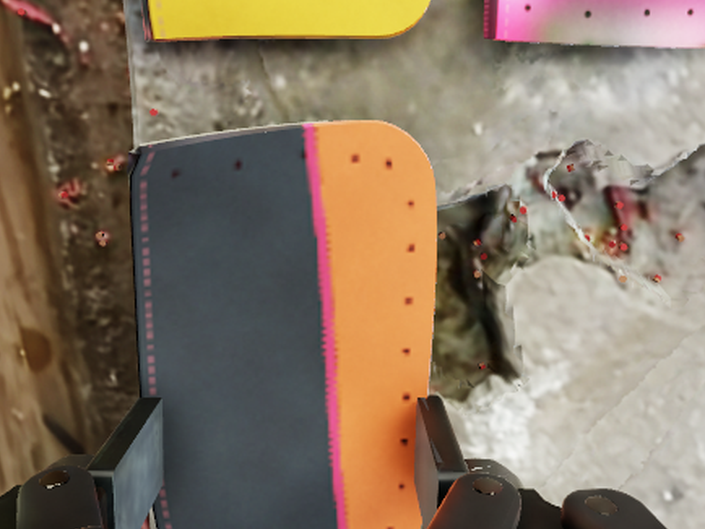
Q: is the camera less than 30 cm away from the spot at (635, 176)
A: yes
Q: closest to cam between the spot at (572, 338) and the flat leather panel seen at (228, 237)?
A: The flat leather panel seen at (228, 237) is the nearer one.
Q: does the spot at (95, 510) exceed 13 cm in distance from the camera
A: no
Q: Which one is more distant from the lens: the spot at (98, 430) or the spot at (436, 140)?
A: That would be the spot at (98, 430).
Q: Where along the depth axis is the spot at (288, 263), counting from the camera?
A: 14.2 cm or so.
Q: If I'm looking through this camera, how far away is the spot at (56, 395)?
A: The spot at (56, 395) sits about 19.9 cm away.
Q: What distance is there between the spot at (95, 510) and the spot at (98, 430)?
A: About 10.9 cm.
